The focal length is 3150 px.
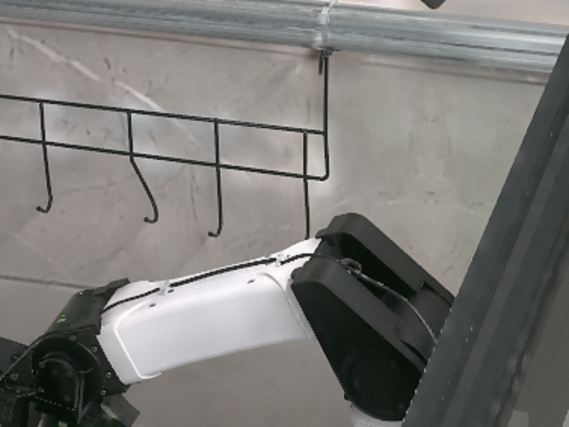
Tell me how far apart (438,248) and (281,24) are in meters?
0.245

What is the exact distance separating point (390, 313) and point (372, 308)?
0.016 metres

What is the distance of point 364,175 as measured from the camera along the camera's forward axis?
8.355ft

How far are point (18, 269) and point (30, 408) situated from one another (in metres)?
0.360

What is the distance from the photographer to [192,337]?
225.7 centimetres

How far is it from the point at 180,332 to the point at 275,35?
0.305 metres

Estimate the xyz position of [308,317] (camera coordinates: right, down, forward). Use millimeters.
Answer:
(17, 72, 2182)

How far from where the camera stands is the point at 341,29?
2.434m

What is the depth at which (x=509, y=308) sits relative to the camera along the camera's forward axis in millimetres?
1209

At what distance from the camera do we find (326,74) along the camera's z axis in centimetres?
247.8

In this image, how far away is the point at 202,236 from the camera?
262.8cm

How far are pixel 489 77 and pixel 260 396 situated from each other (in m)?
0.397

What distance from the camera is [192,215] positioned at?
2619mm

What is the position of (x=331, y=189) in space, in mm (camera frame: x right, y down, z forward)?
(38, -20, 2563)

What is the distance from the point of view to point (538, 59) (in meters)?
2.406

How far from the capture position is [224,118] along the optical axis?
2.558 m

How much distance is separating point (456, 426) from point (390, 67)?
135.4cm

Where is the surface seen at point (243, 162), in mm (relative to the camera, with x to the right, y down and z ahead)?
(-33, -42, 2575)
